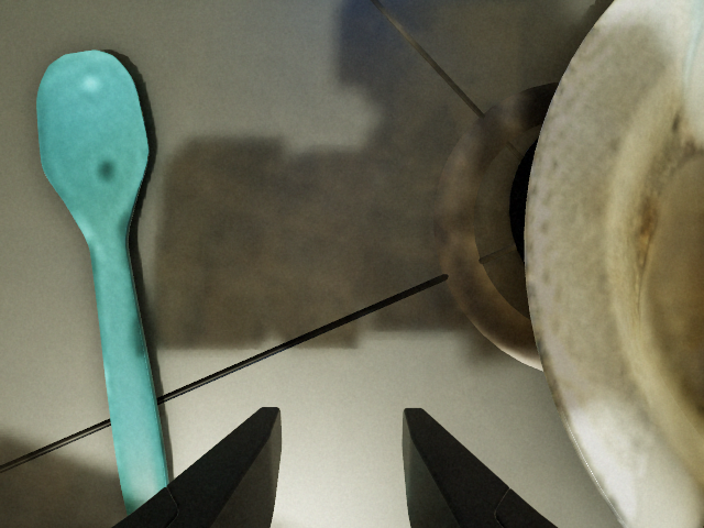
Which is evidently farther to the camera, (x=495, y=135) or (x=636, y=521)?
(x=495, y=135)

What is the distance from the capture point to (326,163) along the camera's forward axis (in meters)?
0.196

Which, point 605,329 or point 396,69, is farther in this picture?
point 396,69

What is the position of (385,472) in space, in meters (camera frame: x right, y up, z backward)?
(0.012, -0.073, -0.181)

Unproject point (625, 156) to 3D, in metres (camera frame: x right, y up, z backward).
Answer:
(0.092, 0.036, -0.175)

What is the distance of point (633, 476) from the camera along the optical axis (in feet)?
0.500

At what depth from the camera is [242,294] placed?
0.189 meters

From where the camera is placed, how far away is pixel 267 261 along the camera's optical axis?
19.1 cm

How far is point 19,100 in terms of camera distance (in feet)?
0.647

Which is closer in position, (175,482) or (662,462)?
(175,482)

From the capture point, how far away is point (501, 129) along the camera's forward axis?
0.649 ft

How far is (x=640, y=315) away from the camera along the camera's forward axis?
0.179 m

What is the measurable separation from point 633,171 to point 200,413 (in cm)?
17.3

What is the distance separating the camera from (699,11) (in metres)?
0.177

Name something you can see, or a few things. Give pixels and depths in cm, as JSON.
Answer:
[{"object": "teal spoon", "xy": [87, 122], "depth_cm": 19.2}]

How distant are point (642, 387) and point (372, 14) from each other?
6.50 inches

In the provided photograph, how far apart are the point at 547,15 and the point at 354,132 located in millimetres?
90

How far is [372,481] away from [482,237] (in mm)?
96
